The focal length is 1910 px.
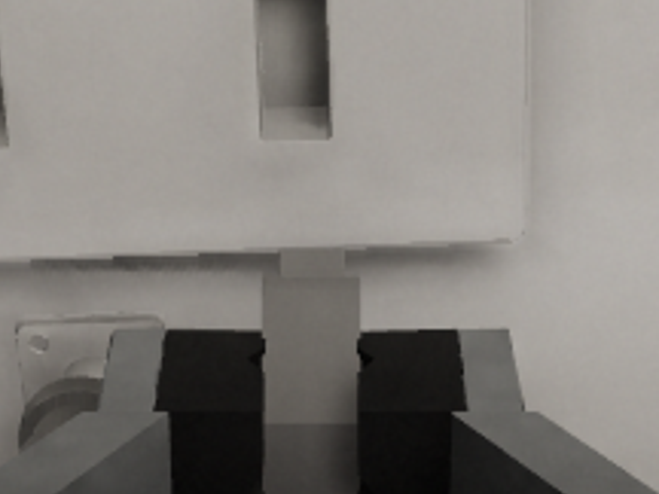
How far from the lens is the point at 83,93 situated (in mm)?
208

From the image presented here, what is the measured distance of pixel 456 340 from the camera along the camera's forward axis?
7.00 inches

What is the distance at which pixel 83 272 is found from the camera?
227 mm

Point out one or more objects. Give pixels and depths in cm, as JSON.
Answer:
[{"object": "small grey peg", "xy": [327, 407], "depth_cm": 17.3}]

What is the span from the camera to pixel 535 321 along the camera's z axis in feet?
0.756

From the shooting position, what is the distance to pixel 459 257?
8.92 inches

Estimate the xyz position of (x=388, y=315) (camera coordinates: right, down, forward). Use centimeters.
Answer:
(0.7, 0.8, 23.0)

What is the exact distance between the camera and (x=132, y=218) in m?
0.215

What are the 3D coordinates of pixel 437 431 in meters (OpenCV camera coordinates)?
(0.009, 0.016, 0.168)

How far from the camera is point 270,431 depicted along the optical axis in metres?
0.172

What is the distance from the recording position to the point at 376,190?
0.214 meters

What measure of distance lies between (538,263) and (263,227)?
34 millimetres
